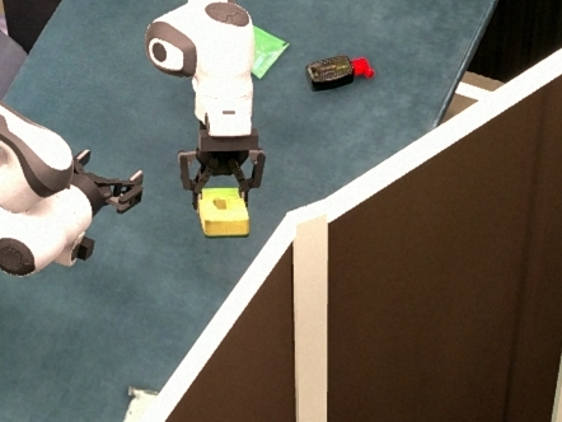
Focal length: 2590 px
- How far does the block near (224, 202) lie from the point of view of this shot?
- 4.10 m
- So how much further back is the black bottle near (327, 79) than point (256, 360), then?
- 1.22 m
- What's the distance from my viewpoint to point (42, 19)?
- 4.70 m
